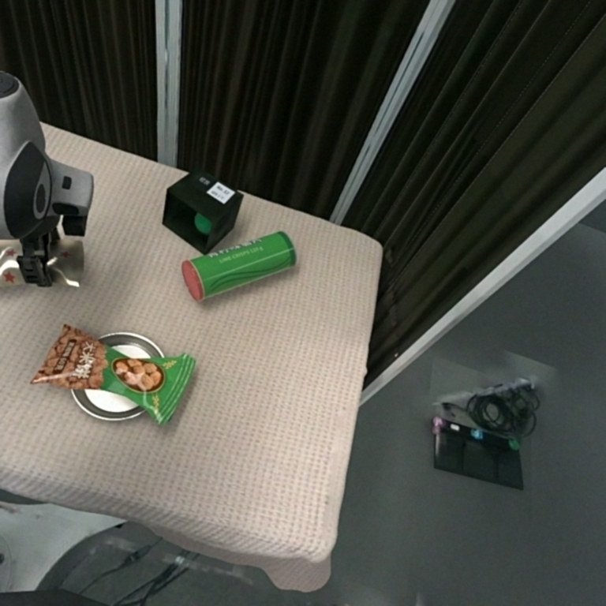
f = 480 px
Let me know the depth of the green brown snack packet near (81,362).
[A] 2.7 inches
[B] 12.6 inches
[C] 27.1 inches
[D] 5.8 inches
[C]
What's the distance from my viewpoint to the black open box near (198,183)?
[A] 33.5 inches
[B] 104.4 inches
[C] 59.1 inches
[A]
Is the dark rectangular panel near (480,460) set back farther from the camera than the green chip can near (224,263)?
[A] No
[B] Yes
[B]
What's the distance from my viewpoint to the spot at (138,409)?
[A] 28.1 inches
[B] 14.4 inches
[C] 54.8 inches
[A]
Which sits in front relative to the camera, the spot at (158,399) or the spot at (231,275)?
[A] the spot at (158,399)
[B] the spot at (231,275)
[A]
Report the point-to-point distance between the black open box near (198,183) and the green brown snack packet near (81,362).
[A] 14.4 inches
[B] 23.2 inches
[A]
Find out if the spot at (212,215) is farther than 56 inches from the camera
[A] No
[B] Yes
[A]
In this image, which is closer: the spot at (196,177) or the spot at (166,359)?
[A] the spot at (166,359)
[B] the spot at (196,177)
[A]
